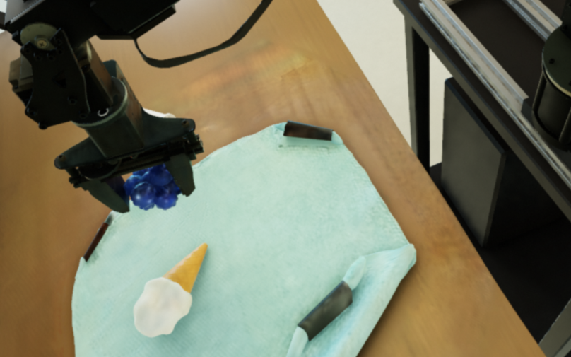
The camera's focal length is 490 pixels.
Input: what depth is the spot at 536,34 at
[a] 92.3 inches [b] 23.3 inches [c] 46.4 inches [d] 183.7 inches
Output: [b]
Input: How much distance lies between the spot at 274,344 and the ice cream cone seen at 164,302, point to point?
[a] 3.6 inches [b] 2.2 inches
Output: [a]
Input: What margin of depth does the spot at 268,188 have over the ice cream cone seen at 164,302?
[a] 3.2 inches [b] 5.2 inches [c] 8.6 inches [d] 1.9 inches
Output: [a]
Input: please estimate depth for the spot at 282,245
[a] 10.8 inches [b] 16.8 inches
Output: [b]
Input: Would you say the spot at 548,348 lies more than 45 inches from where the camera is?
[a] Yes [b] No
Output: [b]
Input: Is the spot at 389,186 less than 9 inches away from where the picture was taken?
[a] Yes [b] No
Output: [b]
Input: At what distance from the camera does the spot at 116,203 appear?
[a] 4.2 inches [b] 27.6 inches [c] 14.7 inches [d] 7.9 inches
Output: [c]
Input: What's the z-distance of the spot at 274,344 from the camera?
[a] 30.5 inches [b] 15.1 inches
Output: [b]
